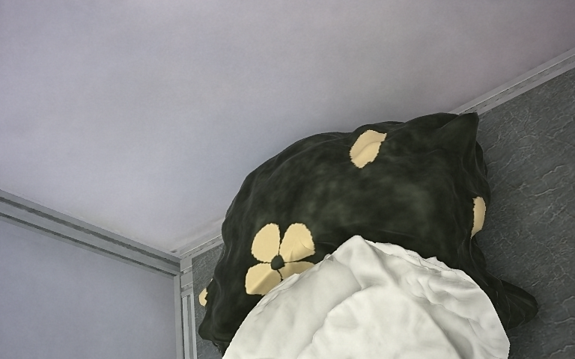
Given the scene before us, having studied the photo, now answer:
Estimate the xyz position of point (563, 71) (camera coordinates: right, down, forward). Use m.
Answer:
(0.344, -0.135, 0.760)

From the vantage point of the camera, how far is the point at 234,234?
0.775m

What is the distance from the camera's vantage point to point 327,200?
0.657m

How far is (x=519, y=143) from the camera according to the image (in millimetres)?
743

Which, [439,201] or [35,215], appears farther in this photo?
[35,215]

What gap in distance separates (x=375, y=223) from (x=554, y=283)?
216 mm

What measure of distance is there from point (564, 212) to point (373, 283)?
0.237m

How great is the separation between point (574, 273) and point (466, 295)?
0.557 feet

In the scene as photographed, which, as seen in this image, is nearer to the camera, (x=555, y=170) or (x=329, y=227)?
(x=329, y=227)

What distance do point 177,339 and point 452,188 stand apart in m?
0.598

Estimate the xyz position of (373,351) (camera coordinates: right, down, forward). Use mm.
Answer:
(87, 174, 617)

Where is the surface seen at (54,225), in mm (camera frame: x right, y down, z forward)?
(-346, 68, 902)

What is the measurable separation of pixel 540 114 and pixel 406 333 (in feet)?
1.079

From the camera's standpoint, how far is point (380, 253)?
630 millimetres

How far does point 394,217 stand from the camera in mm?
607

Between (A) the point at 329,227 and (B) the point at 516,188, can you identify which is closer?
(A) the point at 329,227

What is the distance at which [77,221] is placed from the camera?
0.942 metres

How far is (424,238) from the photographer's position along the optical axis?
1.970ft

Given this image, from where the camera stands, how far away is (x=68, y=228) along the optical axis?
0.922 m

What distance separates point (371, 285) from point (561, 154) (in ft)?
0.922

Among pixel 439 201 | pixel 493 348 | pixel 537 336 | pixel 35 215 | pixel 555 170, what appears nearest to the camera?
pixel 493 348

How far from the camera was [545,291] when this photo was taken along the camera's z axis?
661 mm

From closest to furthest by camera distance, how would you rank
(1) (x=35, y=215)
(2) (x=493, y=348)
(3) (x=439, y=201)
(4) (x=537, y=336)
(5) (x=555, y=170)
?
(2) (x=493, y=348)
(3) (x=439, y=201)
(4) (x=537, y=336)
(5) (x=555, y=170)
(1) (x=35, y=215)
